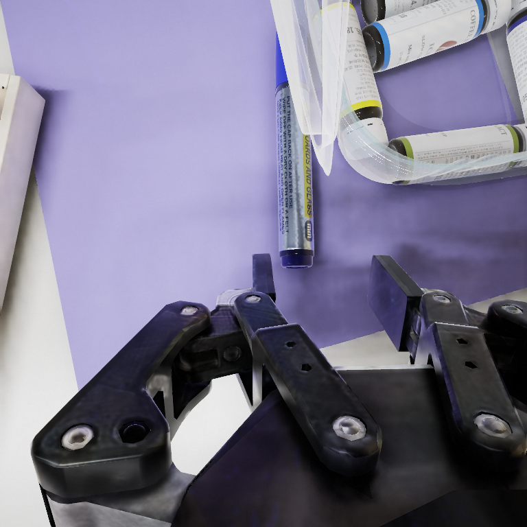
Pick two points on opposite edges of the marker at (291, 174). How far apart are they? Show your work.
Physical size ≈ 1.7 cm
Edges: (277, 175), (312, 174)
Size in the image = √((312 − 277)² + (175 − 174)²) = 35 px
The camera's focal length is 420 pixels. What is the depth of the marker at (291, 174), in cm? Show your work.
Depth = focal length × physical size ÷ size in the image = 420 × 1.7 ÷ 35 = 20.4 cm
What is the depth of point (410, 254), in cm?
22.1
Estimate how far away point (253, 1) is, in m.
0.237
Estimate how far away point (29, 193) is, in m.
0.219
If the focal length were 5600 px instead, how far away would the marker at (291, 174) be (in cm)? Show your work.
Depth = focal length × physical size ÷ size in the image = 5600 × 1.7 ÷ 35 = 272.0 cm
